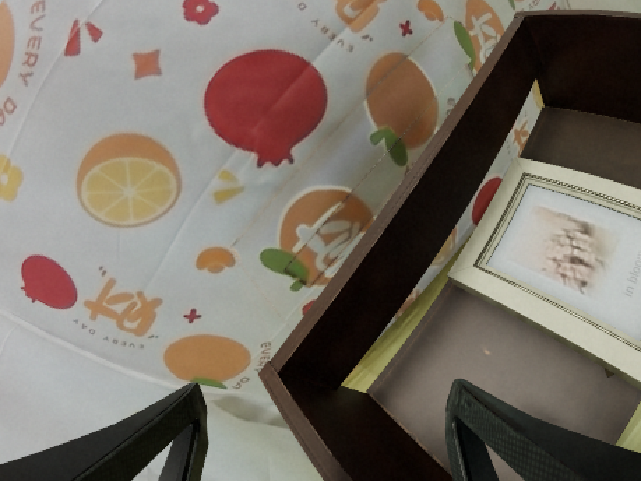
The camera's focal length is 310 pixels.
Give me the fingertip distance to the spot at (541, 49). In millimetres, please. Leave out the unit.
362
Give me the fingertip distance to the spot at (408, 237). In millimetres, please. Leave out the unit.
135
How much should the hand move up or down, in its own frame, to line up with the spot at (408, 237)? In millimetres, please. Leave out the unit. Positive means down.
-20
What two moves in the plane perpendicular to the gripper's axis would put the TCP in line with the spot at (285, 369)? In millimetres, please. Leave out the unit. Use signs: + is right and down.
(-23, 54)
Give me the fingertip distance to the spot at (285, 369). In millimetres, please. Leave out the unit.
100
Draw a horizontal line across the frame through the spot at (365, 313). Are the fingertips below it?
yes
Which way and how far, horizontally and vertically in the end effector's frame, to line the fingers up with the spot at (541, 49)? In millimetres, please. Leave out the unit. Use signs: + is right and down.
(224, -204)
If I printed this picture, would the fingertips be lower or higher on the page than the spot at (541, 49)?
lower
